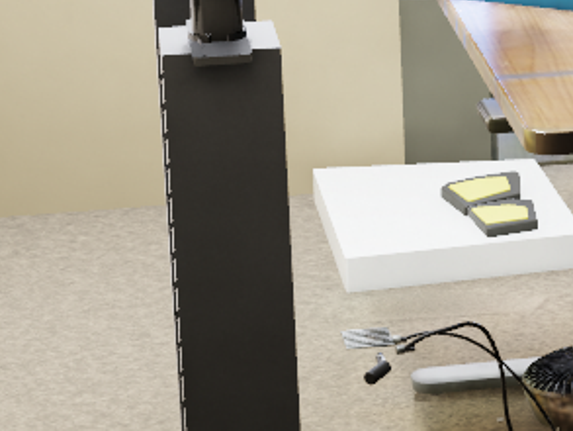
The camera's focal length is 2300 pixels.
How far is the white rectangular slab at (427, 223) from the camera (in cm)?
460.9
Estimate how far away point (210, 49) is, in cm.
270.3
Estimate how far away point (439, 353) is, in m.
4.099
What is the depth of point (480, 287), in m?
4.425
